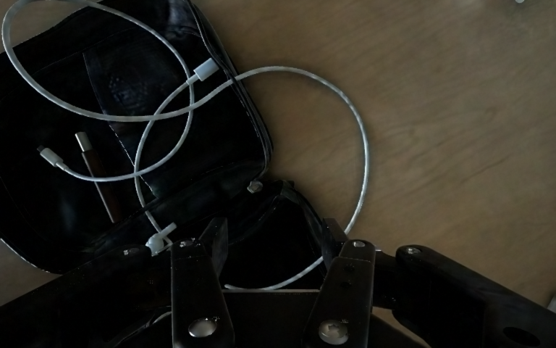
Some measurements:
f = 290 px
The slim brown stick @ (x=82, y=138) and the white tangled strands @ (x=156, y=249) sit about 10.3 centimetres from each other.
The white charging cable @ (x=208, y=64) has a depth from the camera of 20.9 centimetres.
Of the point at (x=204, y=24) and the point at (x=359, y=328), the more remote from the camera is the point at (x=204, y=24).
The distance from the camera to the point at (x=232, y=164) is 22.7 centimetres.
As the crow flies, the white charging cable @ (x=208, y=64) to the point at (x=526, y=328) is 21.2 centimetres.
The white tangled strands @ (x=156, y=249) has a depth from the camera of 23.1 centimetres.
Of the point at (x=397, y=346) and the point at (x=235, y=283), the one nearer the lens is the point at (x=397, y=346).
